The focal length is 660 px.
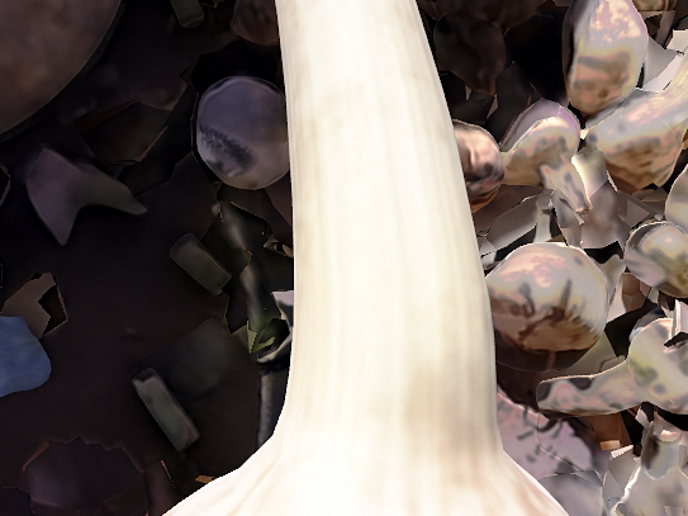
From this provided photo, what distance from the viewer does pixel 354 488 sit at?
6.6 cm

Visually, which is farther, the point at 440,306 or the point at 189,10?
the point at 189,10

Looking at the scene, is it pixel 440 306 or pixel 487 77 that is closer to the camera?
pixel 440 306

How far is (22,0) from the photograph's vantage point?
0.32 meters

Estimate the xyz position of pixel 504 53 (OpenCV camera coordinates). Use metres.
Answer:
(0.085, -0.108, 0.356)

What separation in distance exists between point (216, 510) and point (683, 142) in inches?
13.02

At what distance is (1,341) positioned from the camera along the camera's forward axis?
0.34m

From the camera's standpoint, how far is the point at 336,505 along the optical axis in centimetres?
6.5

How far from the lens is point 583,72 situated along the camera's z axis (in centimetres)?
32.8

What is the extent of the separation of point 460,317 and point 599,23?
301mm

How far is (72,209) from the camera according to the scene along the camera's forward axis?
368 millimetres

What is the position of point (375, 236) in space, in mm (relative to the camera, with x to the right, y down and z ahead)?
(4, -2, 74)

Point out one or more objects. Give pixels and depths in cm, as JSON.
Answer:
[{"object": "cut stalk", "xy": [151, 391], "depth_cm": 33.4}, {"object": "stalk cutting", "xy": [208, 278], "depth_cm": 34.6}, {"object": "small bulb", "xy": [257, 138], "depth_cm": 33.0}]

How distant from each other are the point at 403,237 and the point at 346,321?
11 mm

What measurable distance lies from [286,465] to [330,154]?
0.04 metres

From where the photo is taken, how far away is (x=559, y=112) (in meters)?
0.34

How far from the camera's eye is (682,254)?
0.944 ft

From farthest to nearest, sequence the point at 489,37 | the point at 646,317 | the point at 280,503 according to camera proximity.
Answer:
1. the point at 489,37
2. the point at 646,317
3. the point at 280,503
